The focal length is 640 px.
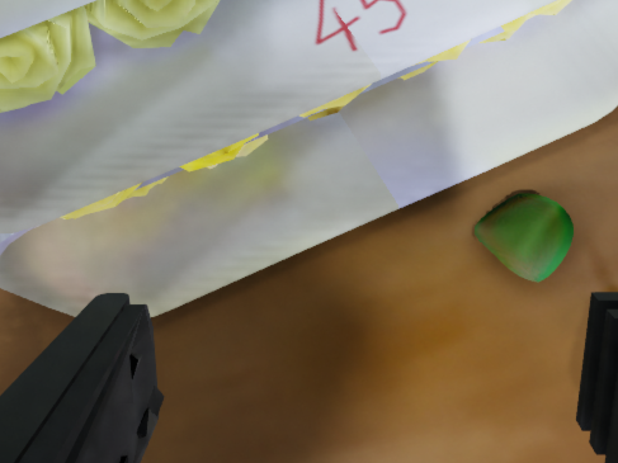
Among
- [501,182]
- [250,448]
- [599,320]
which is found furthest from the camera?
[501,182]

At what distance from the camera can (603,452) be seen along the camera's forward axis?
0.068 m

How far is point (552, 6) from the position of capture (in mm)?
194

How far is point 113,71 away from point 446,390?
0.430 ft

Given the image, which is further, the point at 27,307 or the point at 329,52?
the point at 27,307

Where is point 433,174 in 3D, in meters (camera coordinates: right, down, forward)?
(0.043, -0.020, 0.219)

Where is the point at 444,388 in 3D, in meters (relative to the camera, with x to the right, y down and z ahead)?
(0.041, 0.048, 0.196)

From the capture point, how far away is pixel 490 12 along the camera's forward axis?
0.145 metres

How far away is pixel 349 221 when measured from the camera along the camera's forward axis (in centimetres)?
21.4

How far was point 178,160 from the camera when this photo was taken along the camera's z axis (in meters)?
0.138

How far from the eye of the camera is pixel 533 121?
22.5 cm

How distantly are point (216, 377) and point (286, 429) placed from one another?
27 millimetres

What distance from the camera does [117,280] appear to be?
206 millimetres

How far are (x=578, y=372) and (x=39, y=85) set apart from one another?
0.170 m

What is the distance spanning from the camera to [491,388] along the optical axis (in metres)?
0.196

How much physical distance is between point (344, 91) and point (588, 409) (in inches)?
3.56

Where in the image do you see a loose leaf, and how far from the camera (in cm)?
(527, 251), 20.3 cm
